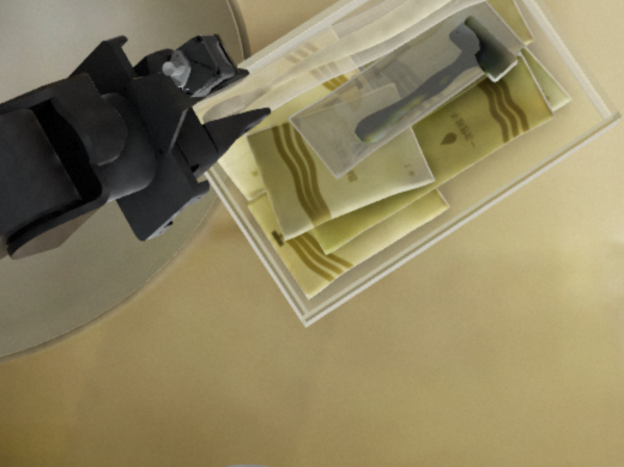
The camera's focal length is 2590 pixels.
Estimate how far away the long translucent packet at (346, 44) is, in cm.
156.5
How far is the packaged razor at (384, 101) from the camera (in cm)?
160.3
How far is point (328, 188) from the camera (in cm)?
155.3
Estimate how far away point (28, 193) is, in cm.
136.3
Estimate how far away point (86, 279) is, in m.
1.664
